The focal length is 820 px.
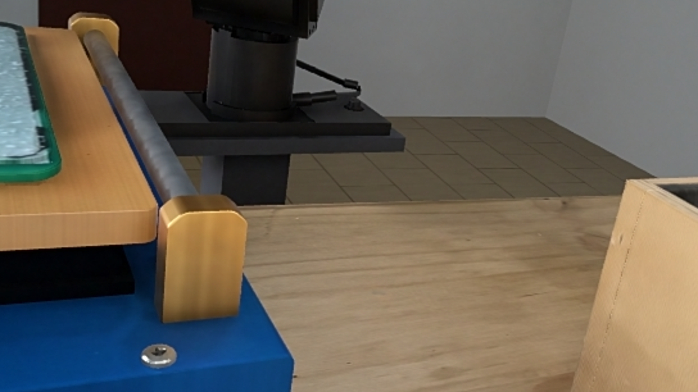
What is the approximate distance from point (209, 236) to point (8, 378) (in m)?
0.06

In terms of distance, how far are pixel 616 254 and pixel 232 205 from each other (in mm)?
136

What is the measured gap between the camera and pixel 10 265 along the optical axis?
0.22 m

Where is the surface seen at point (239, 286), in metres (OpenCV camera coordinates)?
(-0.029, 0.024, 0.225)

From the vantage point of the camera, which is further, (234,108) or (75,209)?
(234,108)

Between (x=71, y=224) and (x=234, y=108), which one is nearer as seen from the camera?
(x=71, y=224)

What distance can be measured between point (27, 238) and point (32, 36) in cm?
17.9

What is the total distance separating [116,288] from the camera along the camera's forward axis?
23.0 centimetres

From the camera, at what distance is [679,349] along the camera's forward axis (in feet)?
0.83

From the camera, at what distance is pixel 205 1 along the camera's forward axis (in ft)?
1.87

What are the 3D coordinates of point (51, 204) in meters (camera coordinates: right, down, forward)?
(-0.074, 0.002, 0.216)

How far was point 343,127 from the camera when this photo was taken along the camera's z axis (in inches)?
24.97

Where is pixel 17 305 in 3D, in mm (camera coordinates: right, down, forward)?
(-84, 28, 221)

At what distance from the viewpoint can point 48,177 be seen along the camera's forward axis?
0.751 feet

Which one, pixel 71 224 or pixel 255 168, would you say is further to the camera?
pixel 255 168

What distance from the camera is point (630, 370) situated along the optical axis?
27.3 centimetres

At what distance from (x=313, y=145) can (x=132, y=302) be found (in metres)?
0.40

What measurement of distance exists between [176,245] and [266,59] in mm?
396

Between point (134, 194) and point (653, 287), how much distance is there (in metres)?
0.16

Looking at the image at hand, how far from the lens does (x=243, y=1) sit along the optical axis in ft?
1.84

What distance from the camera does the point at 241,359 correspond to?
210mm
